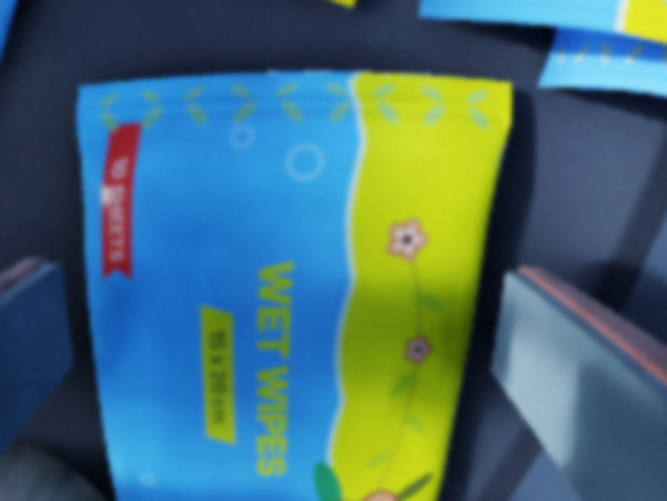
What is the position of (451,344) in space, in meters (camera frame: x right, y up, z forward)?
(0.024, -0.019, 0.115)

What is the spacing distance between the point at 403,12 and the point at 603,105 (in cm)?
4.9

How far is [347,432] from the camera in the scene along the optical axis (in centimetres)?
11.7

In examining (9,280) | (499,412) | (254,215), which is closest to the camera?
(9,280)

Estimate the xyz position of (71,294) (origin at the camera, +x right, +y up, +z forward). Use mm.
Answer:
(-58, -8, 118)

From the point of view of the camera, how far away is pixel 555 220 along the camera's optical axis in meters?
0.123

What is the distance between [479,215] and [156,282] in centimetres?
6.4

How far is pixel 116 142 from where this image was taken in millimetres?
105

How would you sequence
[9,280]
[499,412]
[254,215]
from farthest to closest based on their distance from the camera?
[499,412] > [254,215] > [9,280]

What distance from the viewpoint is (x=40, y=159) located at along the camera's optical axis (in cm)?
11.1

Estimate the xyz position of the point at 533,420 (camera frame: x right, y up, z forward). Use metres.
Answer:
(0.031, -0.025, 0.082)

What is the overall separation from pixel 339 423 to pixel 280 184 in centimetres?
5.1

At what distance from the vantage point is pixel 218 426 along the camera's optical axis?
0.374 feet

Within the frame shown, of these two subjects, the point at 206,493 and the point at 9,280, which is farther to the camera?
the point at 206,493

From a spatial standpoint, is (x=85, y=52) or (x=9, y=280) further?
(x=85, y=52)

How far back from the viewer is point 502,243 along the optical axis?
0.404 feet

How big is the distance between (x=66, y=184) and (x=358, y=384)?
0.075 m

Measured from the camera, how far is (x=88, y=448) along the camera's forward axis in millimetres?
126

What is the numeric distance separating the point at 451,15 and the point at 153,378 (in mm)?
94

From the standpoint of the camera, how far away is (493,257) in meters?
0.124

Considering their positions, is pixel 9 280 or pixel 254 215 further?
pixel 254 215

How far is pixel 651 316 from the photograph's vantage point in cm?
11.7
